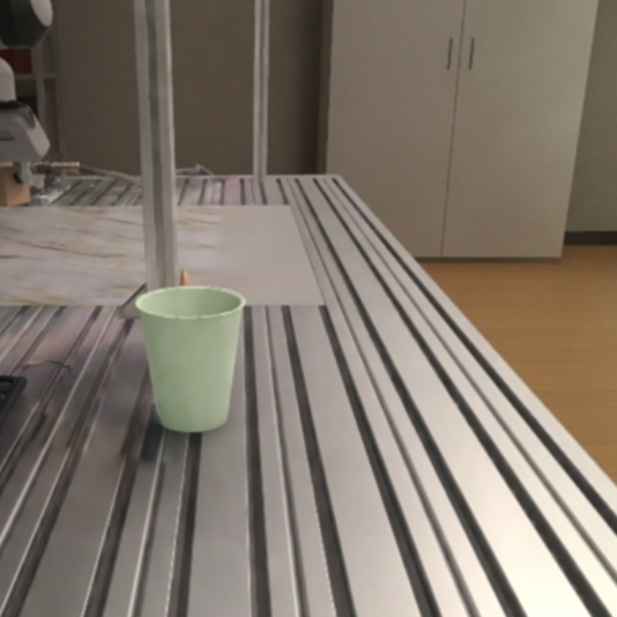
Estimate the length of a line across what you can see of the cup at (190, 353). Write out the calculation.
Actual size ≈ 11.0 cm
Edge pixels: (190, 286), (190, 431)
Apparent size = 431 - 286 = 145 px
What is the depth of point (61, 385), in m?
0.631
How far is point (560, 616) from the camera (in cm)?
36.4
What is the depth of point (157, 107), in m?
0.734
